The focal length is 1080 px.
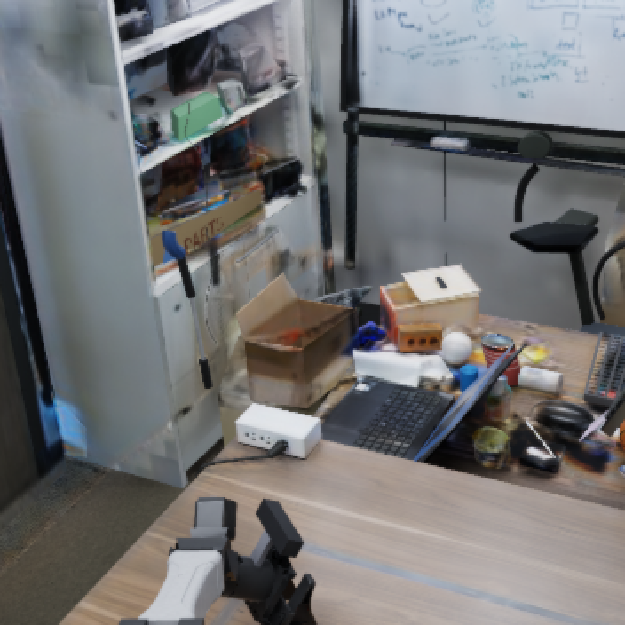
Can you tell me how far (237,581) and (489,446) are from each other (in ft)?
2.536

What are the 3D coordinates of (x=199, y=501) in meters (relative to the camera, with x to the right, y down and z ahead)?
(-0.149, 0.250, 1.442)

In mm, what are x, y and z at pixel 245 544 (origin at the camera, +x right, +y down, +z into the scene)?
(-106, 369, 1744)

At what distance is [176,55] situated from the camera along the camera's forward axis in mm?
3112

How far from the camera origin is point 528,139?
3.134 meters

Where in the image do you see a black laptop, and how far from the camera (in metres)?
(423, 432), 2.173 metres

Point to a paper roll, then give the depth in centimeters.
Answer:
(528, 379), 228.4 centimeters

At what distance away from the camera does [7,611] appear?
113.93 inches

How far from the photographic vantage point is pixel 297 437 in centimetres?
190.8

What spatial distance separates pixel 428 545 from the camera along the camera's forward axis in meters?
1.710

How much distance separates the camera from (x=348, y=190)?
3.266 meters

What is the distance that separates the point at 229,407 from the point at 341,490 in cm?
75.1

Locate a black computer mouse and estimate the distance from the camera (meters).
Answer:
[547, 409], 2.190 meters

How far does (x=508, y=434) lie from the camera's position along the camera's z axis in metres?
2.180

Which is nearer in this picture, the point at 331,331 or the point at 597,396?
the point at 597,396

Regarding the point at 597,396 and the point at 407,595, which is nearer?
the point at 407,595

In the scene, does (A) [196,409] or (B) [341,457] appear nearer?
(B) [341,457]

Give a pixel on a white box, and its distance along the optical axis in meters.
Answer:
(265, 432), 1.937 meters

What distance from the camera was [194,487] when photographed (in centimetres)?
188.2

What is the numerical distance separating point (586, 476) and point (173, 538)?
0.794m

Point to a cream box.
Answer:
[435, 295]

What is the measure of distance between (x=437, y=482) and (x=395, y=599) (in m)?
0.285
